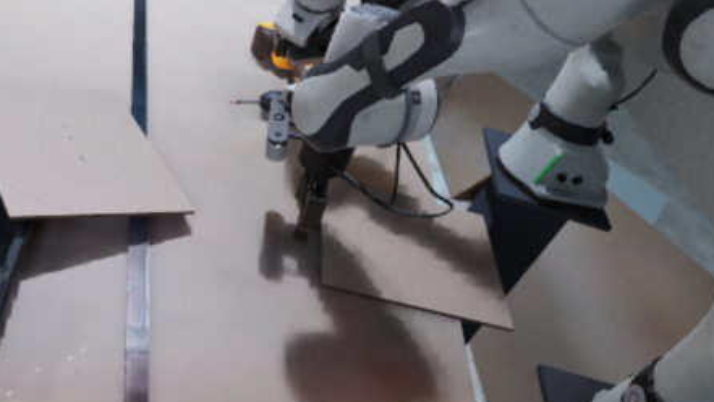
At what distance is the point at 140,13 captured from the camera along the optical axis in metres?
1.284

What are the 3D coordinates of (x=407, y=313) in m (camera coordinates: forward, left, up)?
(0.948, -0.070, -0.163)

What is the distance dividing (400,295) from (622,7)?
1.759ft

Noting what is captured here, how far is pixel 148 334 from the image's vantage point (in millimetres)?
751

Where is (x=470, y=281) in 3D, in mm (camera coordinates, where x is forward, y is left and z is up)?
(1042, -175, -126)

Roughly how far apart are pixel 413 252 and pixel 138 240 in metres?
0.431

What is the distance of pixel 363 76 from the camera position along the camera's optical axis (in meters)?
0.659

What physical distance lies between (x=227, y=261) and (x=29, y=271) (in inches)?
10.18

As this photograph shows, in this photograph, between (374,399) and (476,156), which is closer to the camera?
(374,399)

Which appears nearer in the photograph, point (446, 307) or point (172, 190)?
point (172, 190)

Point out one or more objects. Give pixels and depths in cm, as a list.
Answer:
- flat beige board (65, 138): 89.2 cm
- long black strip (135, 399): 68.7 cm

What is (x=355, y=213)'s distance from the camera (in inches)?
41.79

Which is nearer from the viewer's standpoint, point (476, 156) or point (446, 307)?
point (446, 307)

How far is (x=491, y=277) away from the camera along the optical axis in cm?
106.7

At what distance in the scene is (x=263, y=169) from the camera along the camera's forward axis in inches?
42.11

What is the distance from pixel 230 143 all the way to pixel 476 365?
1.304 metres

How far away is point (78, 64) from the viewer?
3.602ft

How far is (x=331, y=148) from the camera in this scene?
0.730 m
